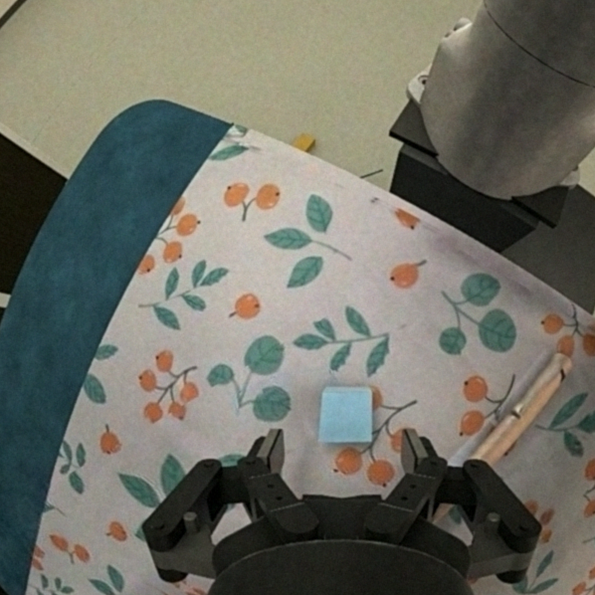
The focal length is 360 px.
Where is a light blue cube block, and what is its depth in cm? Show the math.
Position in the image: (349, 412)
Edge pixels: (320, 414), (371, 414)
Size in pixels = 371 - 320 = 51 px
Real size ≈ 3.4 cm
Distance from the camera = focal length · real size / size in pixels = 360 · 3.4 / 51 = 24.0 cm
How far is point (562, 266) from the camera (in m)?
0.84
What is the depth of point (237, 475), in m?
0.14
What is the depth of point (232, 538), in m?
0.09
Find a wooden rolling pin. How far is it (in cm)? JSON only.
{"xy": [494, 443], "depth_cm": 23.7}
